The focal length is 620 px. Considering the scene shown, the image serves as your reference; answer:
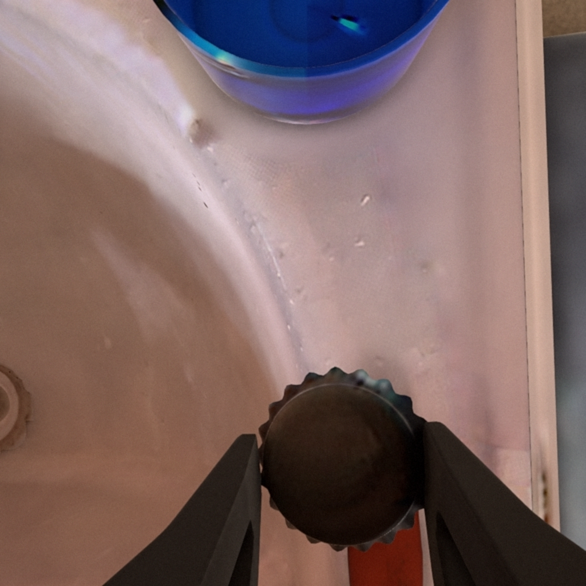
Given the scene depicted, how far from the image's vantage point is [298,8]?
0.731 ft

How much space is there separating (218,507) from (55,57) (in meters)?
0.23

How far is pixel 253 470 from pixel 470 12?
18.5 cm

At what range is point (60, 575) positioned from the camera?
1.120 ft

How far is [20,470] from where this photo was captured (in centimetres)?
45.2

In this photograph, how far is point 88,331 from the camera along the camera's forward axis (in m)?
0.45

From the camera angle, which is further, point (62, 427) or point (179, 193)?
point (62, 427)

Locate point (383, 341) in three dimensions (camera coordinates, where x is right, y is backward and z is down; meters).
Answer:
(0.032, -0.222, 0.017)

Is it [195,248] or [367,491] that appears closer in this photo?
[367,491]

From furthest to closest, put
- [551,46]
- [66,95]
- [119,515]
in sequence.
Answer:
[119,515]
[66,95]
[551,46]

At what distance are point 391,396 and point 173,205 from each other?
25.3cm

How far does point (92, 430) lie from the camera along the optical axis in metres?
0.46

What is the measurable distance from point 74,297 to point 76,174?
104 mm

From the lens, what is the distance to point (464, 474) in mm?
86

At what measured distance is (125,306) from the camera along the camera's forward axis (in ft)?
1.41

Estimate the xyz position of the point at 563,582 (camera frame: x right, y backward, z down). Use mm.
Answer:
(27, -61, 29)

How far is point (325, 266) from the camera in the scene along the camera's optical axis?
22.5 cm
